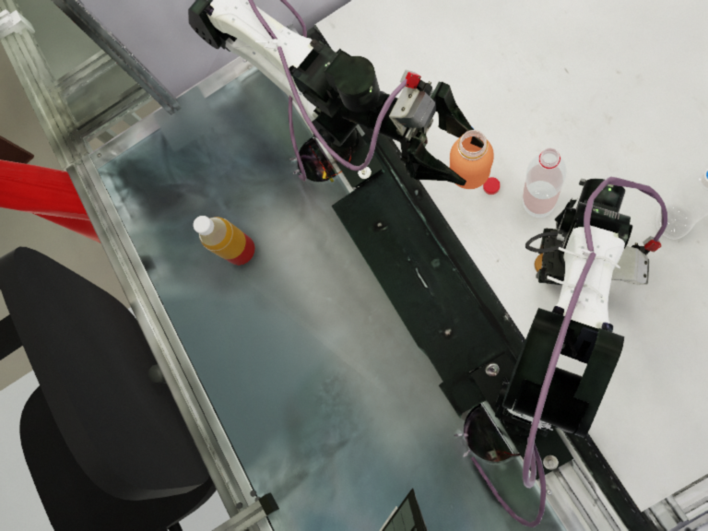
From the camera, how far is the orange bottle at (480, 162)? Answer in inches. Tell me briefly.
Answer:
Roughly 34.4 inches.
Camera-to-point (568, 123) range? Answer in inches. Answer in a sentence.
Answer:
The depth is 45.5 inches.
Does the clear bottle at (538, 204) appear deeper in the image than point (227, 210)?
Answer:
No
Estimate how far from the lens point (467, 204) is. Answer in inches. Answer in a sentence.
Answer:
That's 45.6 inches.
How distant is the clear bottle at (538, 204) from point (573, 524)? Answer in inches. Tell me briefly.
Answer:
20.7 inches
